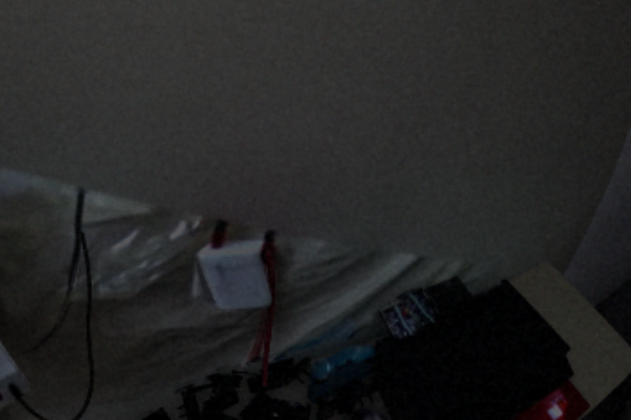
Give your best guess for how wide the white power supply at (x=222, y=291) is. In centimeters, please. Leave out the unit.
5.9
Guess how far the white power supply at (x=222, y=291) is from the lens. In centimeters, please. Leave out the unit.
33.6
